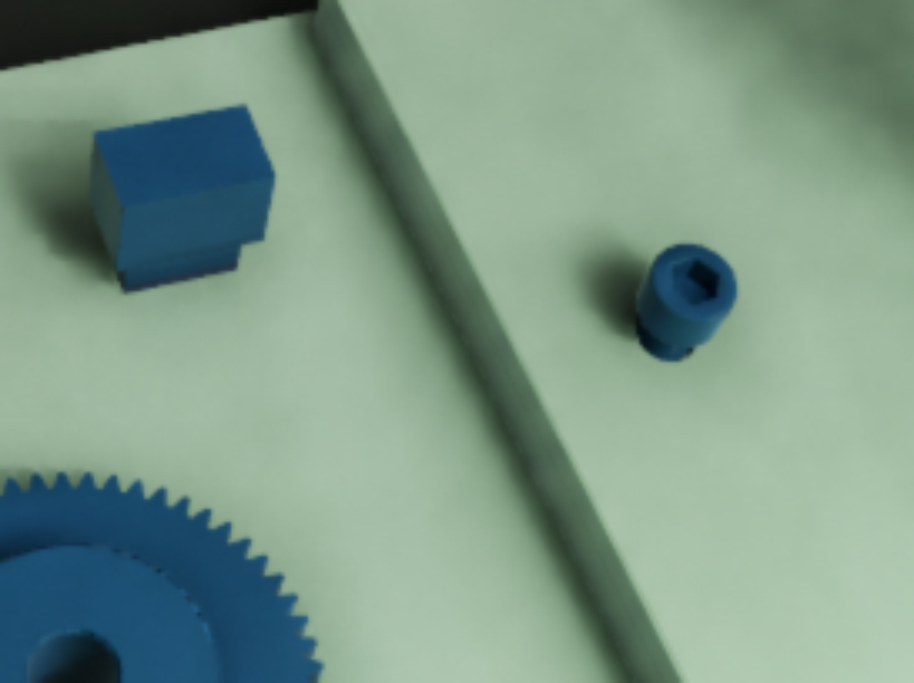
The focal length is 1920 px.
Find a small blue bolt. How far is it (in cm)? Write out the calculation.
Pixel: (684, 302)
Edges: (643, 279), (719, 325)
Apparent size = √((719 − 643)² + (325 − 279)²) = 89 px
True size ≈ 1.2 cm
Distance from the camera = focal length × true size ÷ apparent size = 1920 × 1.2 ÷ 89 = 25.9 cm
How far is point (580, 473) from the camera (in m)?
0.262
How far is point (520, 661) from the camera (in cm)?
26.1
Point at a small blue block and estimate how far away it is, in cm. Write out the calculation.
Pixel: (152, 185)
Edges: (94, 216), (273, 180)
Apparent size = √((273 − 94)² + (216 − 180)²) = 183 px
True size ≈ 2.5 cm
Distance from the camera = focal length × true size ÷ apparent size = 1920 × 2.5 ÷ 183 = 26.2 cm
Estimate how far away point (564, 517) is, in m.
0.269
